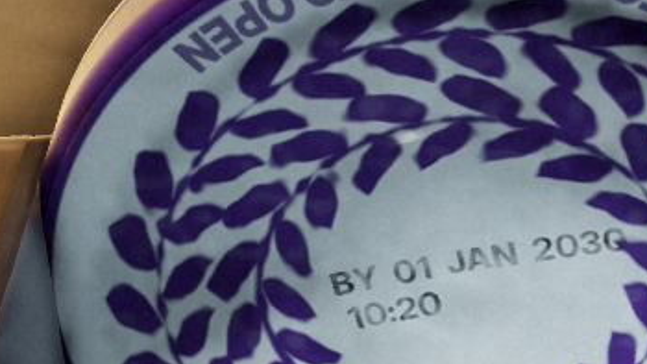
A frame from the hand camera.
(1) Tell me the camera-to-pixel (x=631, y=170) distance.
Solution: 4.8 inches
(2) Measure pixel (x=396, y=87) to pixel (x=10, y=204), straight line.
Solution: 1.1 inches
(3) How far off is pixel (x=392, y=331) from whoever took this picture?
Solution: 5.2 inches
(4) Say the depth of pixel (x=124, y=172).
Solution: 4.8 inches
